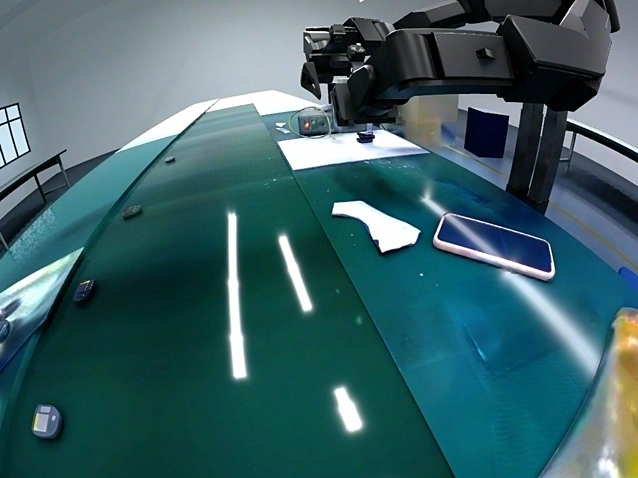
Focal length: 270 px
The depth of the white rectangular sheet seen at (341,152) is 61.5 centimeters.
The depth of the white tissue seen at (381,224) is 34.5 centimeters.
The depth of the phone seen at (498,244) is 28.1 centimeters.
